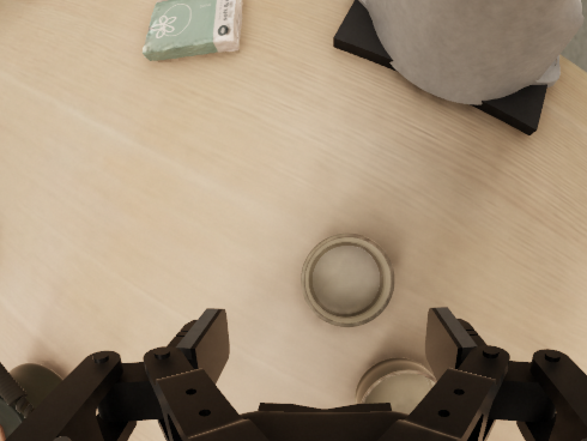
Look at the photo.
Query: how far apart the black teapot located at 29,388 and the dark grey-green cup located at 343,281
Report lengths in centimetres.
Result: about 24.9 cm
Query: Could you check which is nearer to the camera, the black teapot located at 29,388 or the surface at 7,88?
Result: the black teapot located at 29,388
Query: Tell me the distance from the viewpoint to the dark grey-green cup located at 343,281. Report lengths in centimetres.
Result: about 25.6 cm
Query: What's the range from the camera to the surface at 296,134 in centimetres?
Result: about 27.8 cm
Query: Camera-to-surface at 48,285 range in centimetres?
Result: about 28.3 cm
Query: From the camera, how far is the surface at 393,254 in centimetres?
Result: about 25.9 cm
